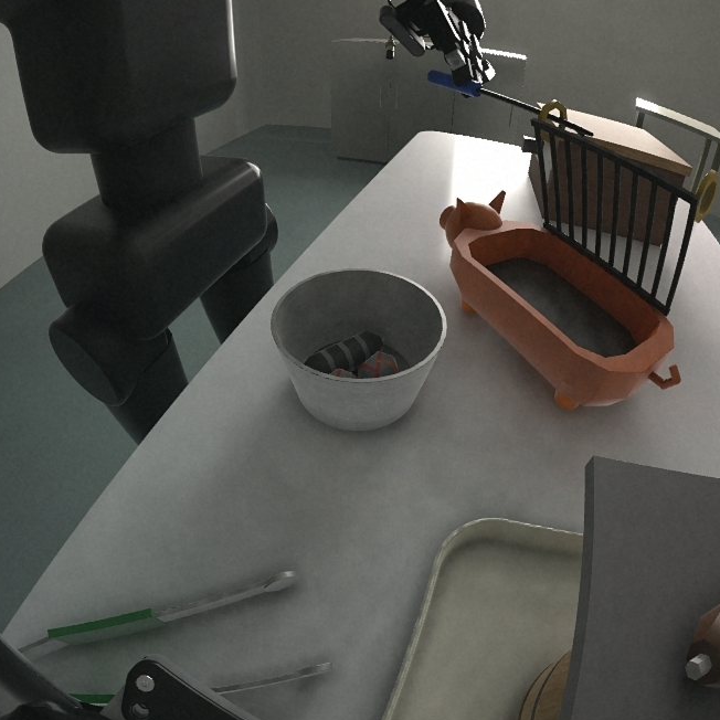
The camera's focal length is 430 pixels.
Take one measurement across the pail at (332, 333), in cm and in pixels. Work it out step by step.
Physical size ≈ 10.8 cm
Opposite edges: (276, 305), (425, 380)
Size in pixels = √((425 - 276)² + (380 - 305)²) = 167 px
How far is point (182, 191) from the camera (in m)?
0.420
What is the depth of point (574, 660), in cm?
6.8
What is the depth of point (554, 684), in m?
0.110
